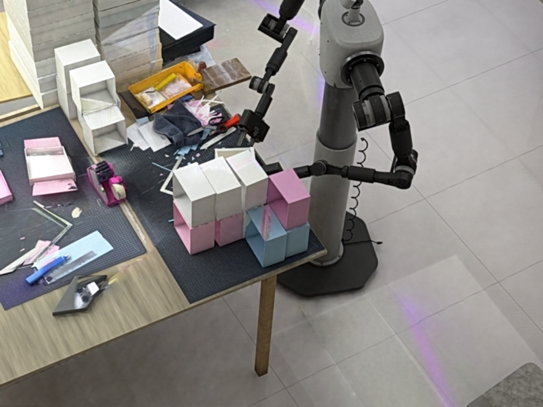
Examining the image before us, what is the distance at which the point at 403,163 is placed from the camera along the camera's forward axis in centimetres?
462.7

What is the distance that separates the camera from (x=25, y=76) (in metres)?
5.21

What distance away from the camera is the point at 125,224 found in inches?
184.27

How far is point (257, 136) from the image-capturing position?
486.6 centimetres

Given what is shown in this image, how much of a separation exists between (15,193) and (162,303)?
81.8 centimetres

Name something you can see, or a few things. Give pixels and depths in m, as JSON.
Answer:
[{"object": "white paper sheets", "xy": [144, 129], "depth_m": 5.004}, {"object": "black cutting mat", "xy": [206, 270], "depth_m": 4.550}, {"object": "pink box", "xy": [295, 197], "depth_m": 4.393}, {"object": "white box", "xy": [90, 94], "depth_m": 4.914}]

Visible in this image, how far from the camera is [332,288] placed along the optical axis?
18.012 feet

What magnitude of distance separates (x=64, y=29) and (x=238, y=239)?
1.16 m

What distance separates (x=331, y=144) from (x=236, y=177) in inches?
21.29

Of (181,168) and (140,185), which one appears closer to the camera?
(181,168)

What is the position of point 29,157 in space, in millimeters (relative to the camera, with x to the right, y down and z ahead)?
(-1005, -189, 4828)

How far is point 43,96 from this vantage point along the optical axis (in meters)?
5.06

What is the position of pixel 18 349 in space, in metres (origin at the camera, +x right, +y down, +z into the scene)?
(-0.930, 0.538, 4.272)

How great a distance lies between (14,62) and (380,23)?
5.834ft

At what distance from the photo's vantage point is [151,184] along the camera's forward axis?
15.823 ft

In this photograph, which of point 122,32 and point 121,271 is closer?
point 121,271

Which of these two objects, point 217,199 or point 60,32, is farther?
point 60,32

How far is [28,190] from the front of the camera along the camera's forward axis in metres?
4.77
